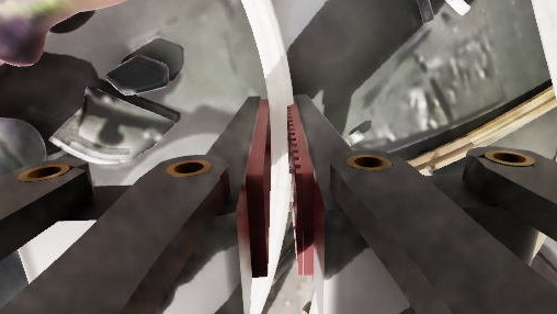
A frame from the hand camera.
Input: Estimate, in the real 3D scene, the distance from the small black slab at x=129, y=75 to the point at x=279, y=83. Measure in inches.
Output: ~2 in
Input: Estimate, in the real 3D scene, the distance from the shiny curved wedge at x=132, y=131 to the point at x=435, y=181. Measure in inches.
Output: ~5 in
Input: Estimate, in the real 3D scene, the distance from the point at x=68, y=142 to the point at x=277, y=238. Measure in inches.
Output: ~4 in
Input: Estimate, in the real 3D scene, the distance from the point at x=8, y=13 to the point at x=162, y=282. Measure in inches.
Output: ~5 in
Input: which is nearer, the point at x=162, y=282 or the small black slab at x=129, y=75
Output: the point at x=162, y=282
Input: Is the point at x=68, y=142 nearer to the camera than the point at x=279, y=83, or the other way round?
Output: the point at x=279, y=83
